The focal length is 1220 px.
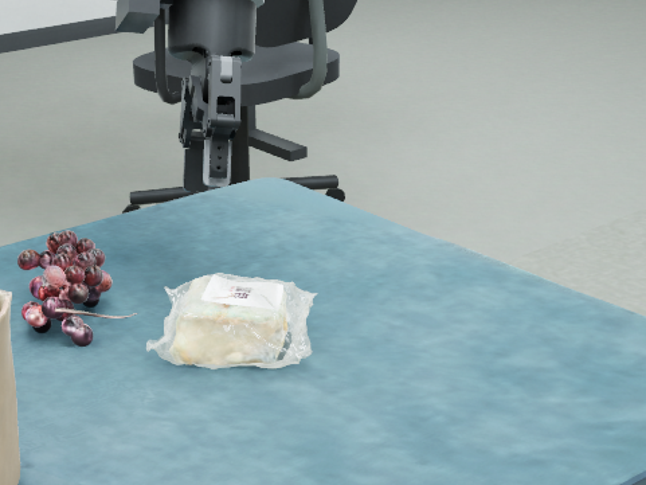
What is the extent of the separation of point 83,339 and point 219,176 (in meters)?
0.205

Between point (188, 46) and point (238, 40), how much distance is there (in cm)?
4.2

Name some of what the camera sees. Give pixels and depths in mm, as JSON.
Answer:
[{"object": "plastic wrapped bread", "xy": [214, 331], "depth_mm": 1032}]

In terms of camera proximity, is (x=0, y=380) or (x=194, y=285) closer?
(x=0, y=380)

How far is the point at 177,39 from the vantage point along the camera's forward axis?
1023 mm

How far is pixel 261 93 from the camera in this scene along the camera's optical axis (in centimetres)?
301.0

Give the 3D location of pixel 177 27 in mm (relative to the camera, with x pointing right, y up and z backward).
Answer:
(-122, 180, -1024)

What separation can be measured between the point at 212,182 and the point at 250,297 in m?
0.116

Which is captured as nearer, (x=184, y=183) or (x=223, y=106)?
(x=223, y=106)

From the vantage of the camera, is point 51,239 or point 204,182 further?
point 51,239

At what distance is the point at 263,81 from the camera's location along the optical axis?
3008 mm

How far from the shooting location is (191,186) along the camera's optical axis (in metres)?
1.088

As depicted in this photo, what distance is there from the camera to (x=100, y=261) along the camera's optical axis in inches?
44.91

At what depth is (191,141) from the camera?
109.0cm

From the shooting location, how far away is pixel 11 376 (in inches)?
32.79

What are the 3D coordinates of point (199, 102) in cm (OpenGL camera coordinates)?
(-10.2, 11.6, -100.9)

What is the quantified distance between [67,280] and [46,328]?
0.167 feet

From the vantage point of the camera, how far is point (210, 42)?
101.3 centimetres
